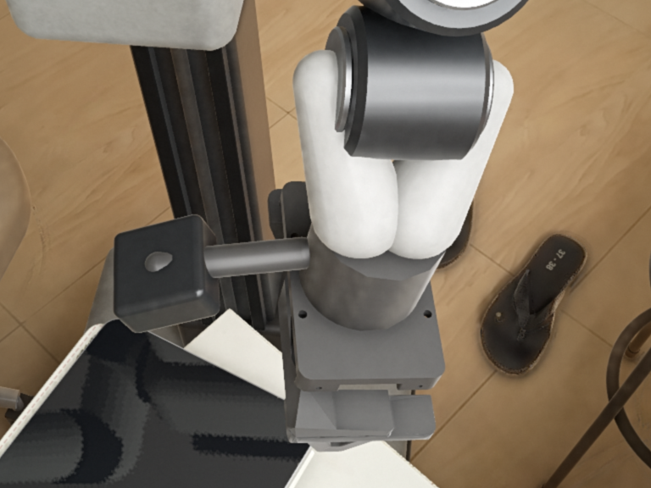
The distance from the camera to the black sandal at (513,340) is 159 centimeters.
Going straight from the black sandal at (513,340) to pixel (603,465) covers 23 centimeters.
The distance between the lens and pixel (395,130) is 37 centimeters.
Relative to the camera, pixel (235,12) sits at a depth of 72 centimeters.
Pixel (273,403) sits 68 centimeters from the camera.
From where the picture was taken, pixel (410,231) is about 40 centimeters away.
